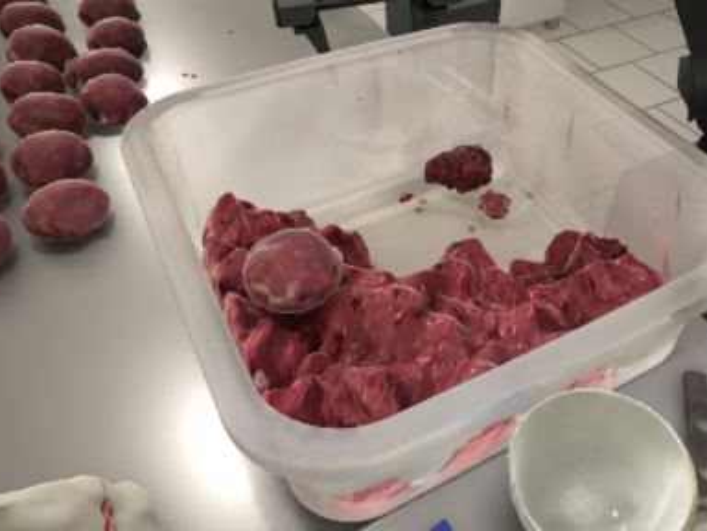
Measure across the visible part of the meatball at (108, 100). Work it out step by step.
Real size ≈ 6.2 cm
Edges: (90, 117), (130, 81)
Size in pixels = √((130 - 90)² + (117 - 81)²) = 54 px
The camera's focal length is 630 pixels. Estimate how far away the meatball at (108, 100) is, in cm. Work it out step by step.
Distance from the camera = focal length · real size / size in pixels = 630 · 6.2 / 54 = 72.3 cm
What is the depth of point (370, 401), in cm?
39.8
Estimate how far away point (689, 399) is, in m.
0.43
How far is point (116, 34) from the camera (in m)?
0.80
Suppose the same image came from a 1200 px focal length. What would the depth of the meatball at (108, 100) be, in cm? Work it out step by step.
Distance from the camera = focal length · real size / size in pixels = 1200 · 6.2 / 54 = 137.8 cm
